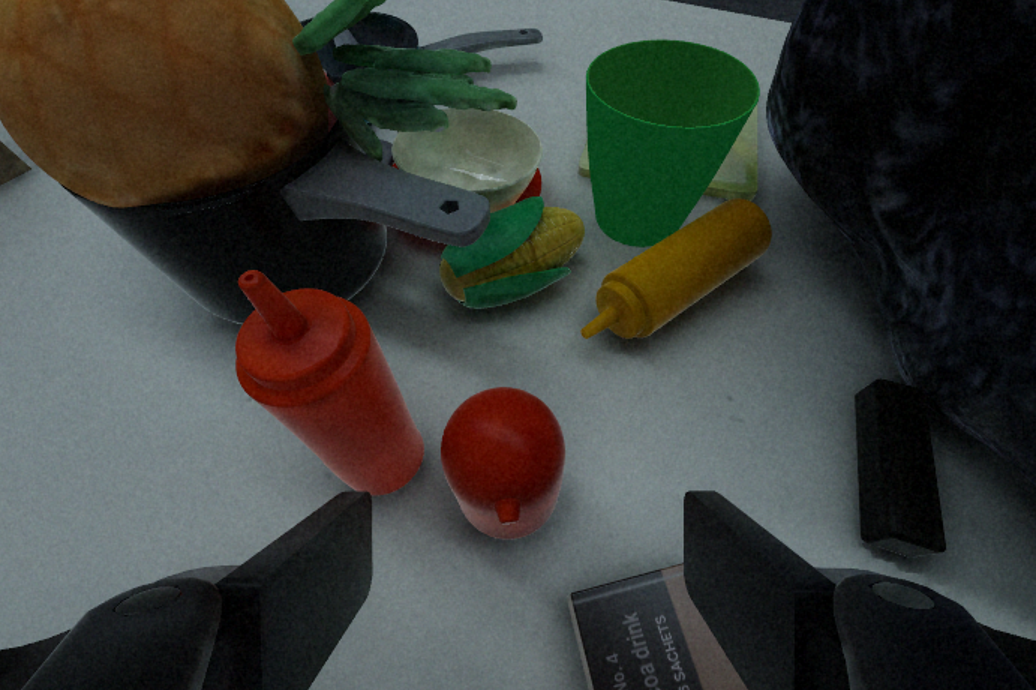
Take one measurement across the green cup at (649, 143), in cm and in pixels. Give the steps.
True size ≈ 6.6 cm
Opposite edges: (588, 143), (734, 143)
Apparent size = 734 - 588 = 146 px
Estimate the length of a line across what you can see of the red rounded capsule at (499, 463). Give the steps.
True size ≈ 3.8 cm
Opposite edges: (442, 463), (564, 463)
Apparent size = 564 - 442 = 122 px
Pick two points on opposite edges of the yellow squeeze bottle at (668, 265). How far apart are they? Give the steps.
True size ≈ 3.4 cm
Opposite edges: (655, 244), (692, 304)
Apparent size = √((692 - 655)² + (304 - 244)²) = 70 px
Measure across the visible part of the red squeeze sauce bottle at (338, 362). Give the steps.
True size ≈ 3.5 cm
Opposite edges: (283, 424), (371, 327)
Apparent size = √((371 - 283)² + (424 - 327)²) = 131 px
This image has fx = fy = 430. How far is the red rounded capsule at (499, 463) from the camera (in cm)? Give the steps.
Distance from the camera = focal length × true size / apparent size = 430 × 3.8 / 122 = 13.4 cm
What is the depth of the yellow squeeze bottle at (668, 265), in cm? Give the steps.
Distance from the camera = focal length × true size / apparent size = 430 × 3.4 / 70 = 20.9 cm
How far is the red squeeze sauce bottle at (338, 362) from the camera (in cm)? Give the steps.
Distance from the camera = focal length × true size / apparent size = 430 × 3.5 / 131 = 11.5 cm
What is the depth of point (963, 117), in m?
0.146
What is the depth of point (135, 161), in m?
0.134
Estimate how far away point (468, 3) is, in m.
0.431
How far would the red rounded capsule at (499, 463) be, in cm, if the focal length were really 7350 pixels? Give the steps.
Distance from the camera = focal length × true size / apparent size = 7350 × 3.8 / 122 = 228.9 cm
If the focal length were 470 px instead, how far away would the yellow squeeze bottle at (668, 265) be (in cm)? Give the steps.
Distance from the camera = focal length × true size / apparent size = 470 × 3.4 / 70 = 22.8 cm
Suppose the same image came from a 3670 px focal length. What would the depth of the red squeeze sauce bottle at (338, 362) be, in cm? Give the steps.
Distance from the camera = focal length × true size / apparent size = 3670 × 3.5 / 131 = 98.1 cm
